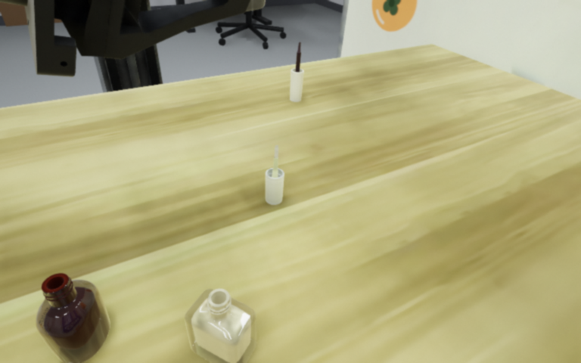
Judge whether the clear glass polish bottle at 225,326 lies more than 30 cm away from the camera. (yes/no) No.
Judge whether the white polish cap at 277,186 lies more than 50 cm away from the camera. (yes/no) No.
Judge whether the dark polish bottle at 66,332 lies more than 30 cm away from the camera. (yes/no) No.
Judge whether the spot at 467,82 lies more than 100 cm away from the camera. (yes/no) No.
Judge whether the spot at 423,269 lies more than 40 cm away from the camera. (yes/no) No.
